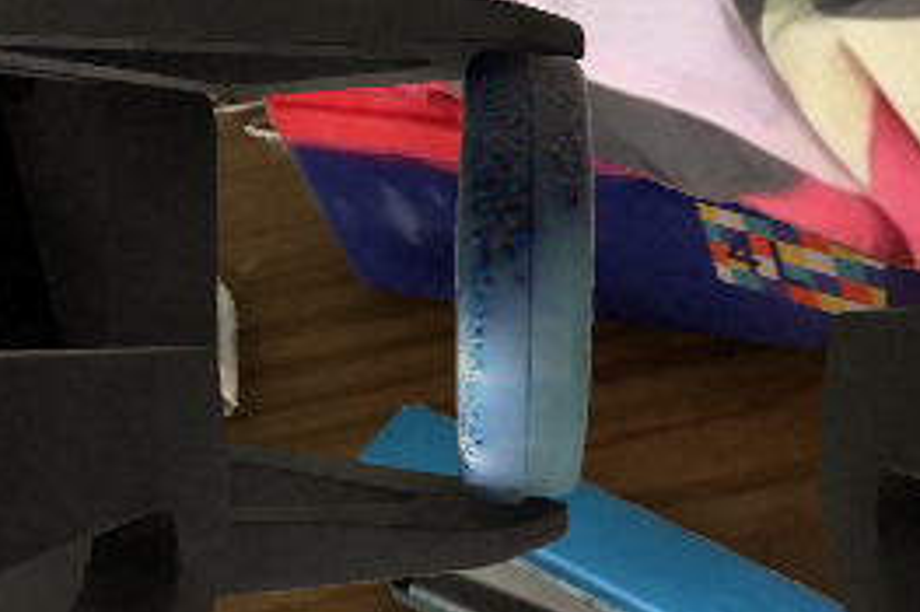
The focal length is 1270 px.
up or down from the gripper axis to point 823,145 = down
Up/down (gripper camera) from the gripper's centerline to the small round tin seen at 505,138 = up
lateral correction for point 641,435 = right
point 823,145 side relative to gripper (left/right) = right
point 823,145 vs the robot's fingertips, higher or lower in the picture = higher
